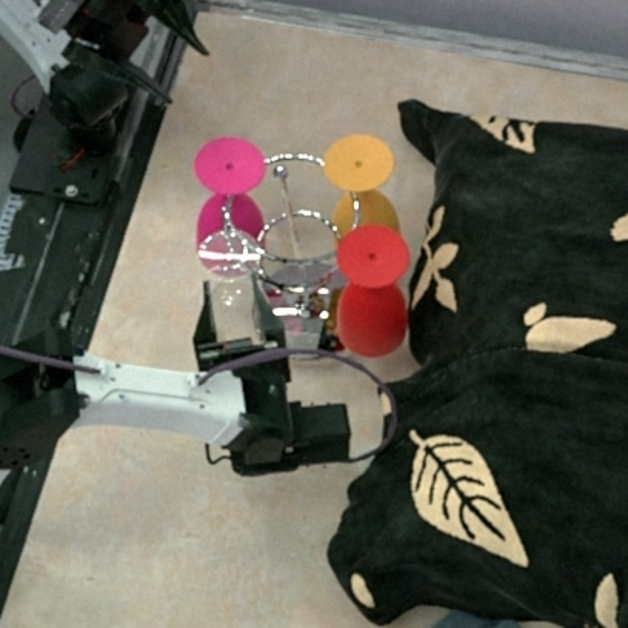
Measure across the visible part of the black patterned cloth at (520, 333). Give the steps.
Real span: about 58.9 cm
Edges: (481, 618), (550, 121)
Apparent span = sqrt((550 - 481)^2 + (618 - 121)^2) = 502 px
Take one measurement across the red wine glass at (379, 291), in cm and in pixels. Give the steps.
Real span: about 6.7 cm
Edges: (342, 291), (401, 291)
Apparent span = 401 - 342 = 59 px
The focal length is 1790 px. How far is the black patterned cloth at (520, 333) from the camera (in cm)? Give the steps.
Depth = focal length * real span / apparent span = 1790 * 58.9 / 502 = 210.0 cm
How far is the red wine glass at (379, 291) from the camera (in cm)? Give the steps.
Depth = focal length * real span / apparent span = 1790 * 6.7 / 59 = 203.3 cm
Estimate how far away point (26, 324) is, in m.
2.177
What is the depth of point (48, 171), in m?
2.262
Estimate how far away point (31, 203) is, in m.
2.250
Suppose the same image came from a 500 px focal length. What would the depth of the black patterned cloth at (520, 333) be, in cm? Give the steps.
Depth = focal length * real span / apparent span = 500 * 58.9 / 502 = 58.7 cm
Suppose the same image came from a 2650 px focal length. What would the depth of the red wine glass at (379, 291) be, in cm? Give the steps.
Depth = focal length * real span / apparent span = 2650 * 6.7 / 59 = 300.9 cm
